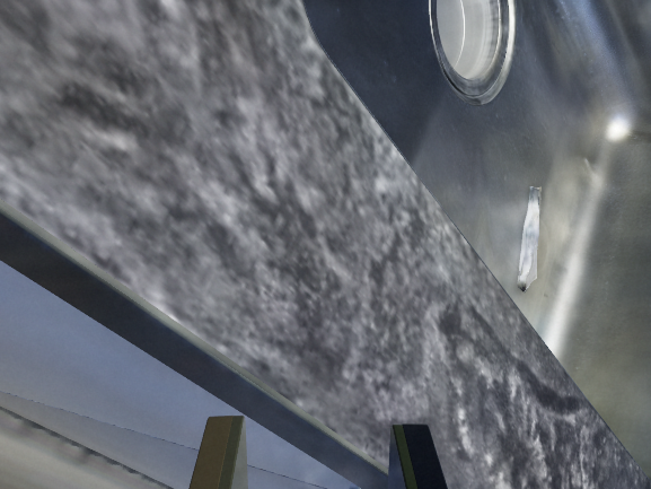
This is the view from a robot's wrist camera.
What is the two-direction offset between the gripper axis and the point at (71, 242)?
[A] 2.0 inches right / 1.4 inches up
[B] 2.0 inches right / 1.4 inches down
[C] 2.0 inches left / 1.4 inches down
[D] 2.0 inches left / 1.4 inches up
[D] 2.0 inches left / 1.4 inches up

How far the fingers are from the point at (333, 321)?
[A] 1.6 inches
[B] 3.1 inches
[B] 3.1 inches

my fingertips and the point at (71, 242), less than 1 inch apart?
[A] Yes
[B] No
[B] No

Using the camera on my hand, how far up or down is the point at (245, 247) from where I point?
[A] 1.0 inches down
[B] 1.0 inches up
[B] 1.0 inches up

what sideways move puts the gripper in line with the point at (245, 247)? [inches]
0.7 inches left.

